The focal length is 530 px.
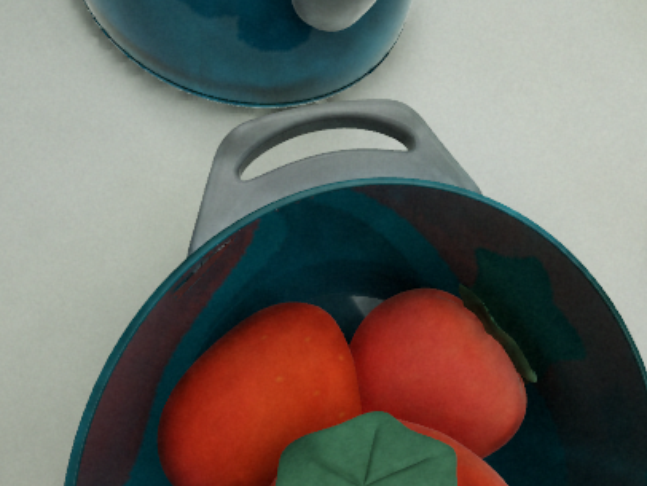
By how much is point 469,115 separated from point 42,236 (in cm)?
15.7

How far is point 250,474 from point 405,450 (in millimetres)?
42

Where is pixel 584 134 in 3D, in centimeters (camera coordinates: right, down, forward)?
(11.5, -4.8, 21.2)

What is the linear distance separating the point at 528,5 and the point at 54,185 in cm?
20.3

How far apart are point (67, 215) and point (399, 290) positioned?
111mm

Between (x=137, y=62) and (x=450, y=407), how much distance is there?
155 mm

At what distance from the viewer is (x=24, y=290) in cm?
18.0

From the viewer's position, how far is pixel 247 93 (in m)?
0.187

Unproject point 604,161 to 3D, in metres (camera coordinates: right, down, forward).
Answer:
(0.123, -0.036, 0.210)

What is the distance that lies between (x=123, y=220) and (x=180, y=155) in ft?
0.094

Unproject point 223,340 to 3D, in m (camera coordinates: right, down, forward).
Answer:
(-0.024, 0.024, 0.144)

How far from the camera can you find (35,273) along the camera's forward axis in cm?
18.2

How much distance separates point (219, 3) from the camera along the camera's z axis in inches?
6.11

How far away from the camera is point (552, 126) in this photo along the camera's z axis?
21.1 cm

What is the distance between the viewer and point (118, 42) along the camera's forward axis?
0.624ft

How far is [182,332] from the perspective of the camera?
0.135 meters

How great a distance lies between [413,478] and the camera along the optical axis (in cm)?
9.4

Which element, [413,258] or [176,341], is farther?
[413,258]

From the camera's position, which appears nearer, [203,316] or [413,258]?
[203,316]

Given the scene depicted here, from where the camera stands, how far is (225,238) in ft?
0.345
